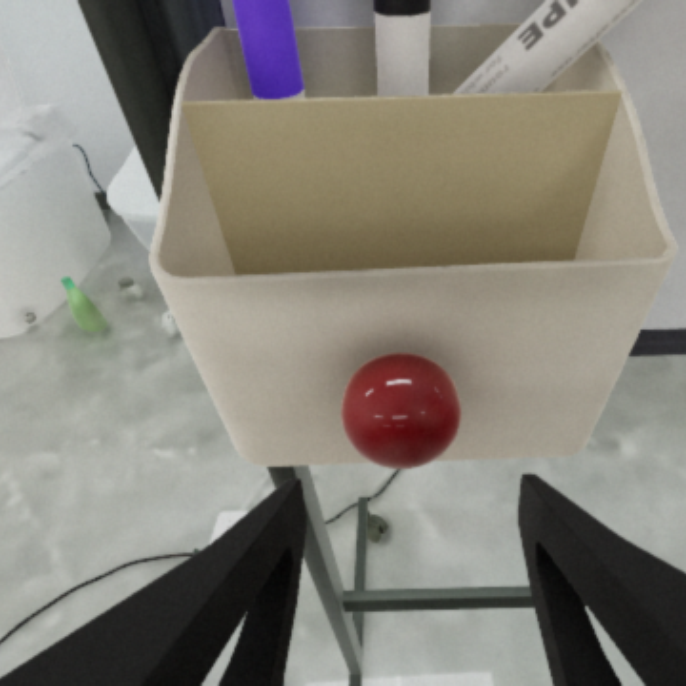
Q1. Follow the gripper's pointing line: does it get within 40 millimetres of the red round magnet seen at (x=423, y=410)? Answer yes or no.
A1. yes

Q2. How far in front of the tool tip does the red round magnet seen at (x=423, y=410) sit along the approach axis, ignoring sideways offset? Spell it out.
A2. five millimetres

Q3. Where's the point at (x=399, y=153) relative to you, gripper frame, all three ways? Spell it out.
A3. three millimetres left, seventy-two millimetres up, fifty-eight millimetres forward

